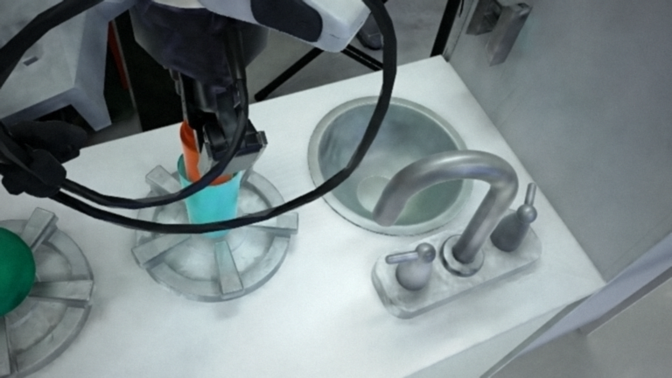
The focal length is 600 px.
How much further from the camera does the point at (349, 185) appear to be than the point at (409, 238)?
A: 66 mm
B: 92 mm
B: 92 mm

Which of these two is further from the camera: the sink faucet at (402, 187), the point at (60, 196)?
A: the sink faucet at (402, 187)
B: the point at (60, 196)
A: the sink faucet at (402, 187)

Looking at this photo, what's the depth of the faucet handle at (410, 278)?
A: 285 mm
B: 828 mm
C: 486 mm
C: 486 mm

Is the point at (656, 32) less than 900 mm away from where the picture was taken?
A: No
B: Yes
B: Yes

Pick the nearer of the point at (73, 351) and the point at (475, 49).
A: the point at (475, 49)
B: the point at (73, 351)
B: the point at (73, 351)

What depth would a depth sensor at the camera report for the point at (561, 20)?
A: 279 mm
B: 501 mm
B: 501 mm

